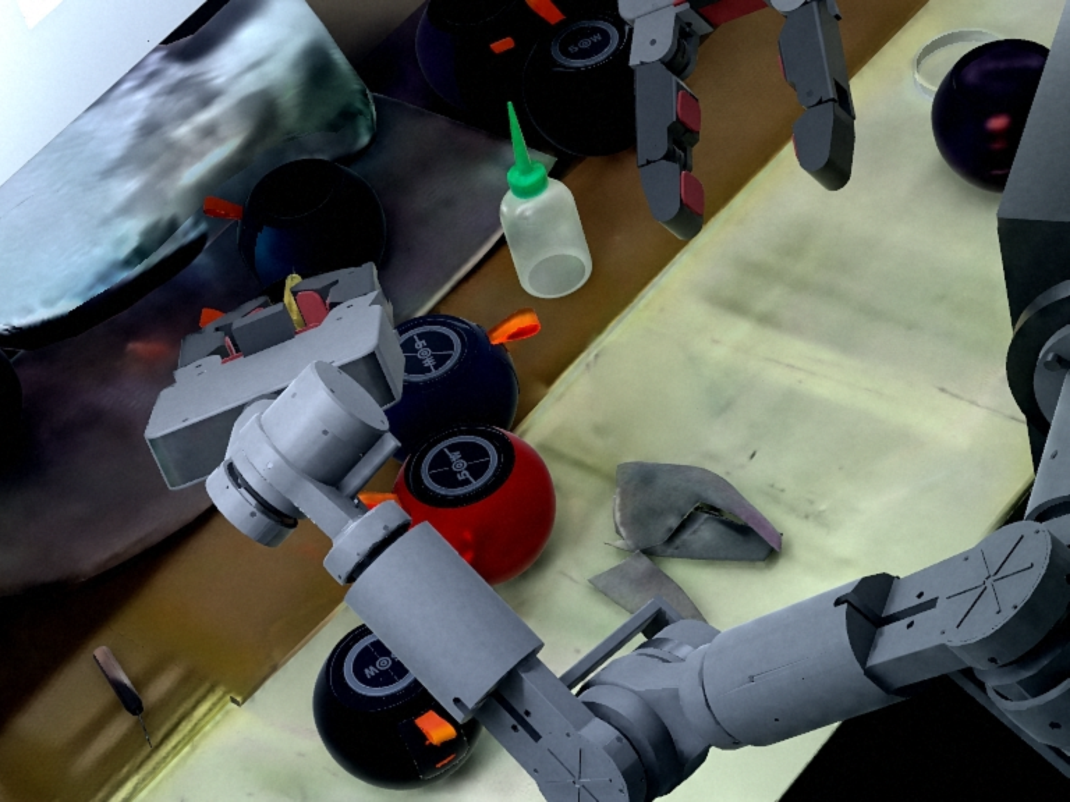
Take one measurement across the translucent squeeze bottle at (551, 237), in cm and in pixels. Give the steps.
Physical size ≈ 6.5 cm
Edges: (509, 251), (582, 228)
Size in pixels = √((582 - 509)² + (251 - 228)²) = 77 px
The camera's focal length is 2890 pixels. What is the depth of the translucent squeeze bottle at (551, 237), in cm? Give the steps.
Distance = focal length × physical size / size in pixels = 2890 × 6.5 / 77 = 244.0 cm
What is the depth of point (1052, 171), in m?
1.726
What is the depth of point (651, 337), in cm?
247.1
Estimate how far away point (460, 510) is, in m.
2.259
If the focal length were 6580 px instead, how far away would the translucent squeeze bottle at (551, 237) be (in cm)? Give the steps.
Distance = focal length × physical size / size in pixels = 6580 × 6.5 / 77 = 555.5 cm
